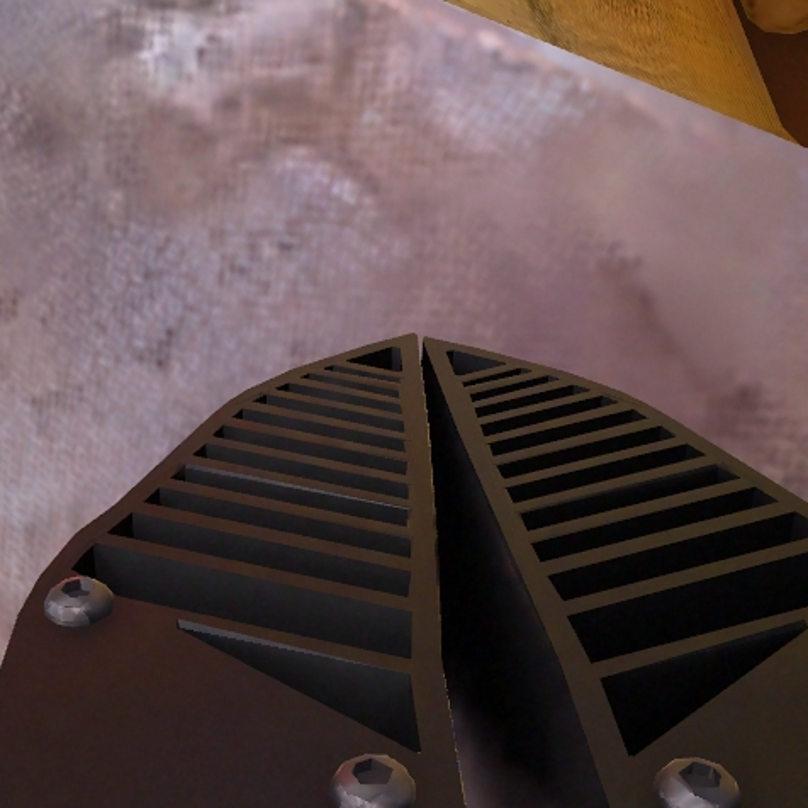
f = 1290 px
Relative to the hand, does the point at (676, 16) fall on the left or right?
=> right
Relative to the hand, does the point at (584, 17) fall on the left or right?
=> right
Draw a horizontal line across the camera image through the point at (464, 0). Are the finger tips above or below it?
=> below
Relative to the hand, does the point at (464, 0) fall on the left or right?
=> right
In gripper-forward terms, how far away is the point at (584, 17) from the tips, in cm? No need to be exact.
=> 24 cm
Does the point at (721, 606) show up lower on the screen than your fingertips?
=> yes
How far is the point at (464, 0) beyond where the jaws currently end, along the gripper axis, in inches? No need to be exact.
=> 6 in
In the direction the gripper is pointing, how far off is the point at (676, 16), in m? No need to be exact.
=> 0.36 m
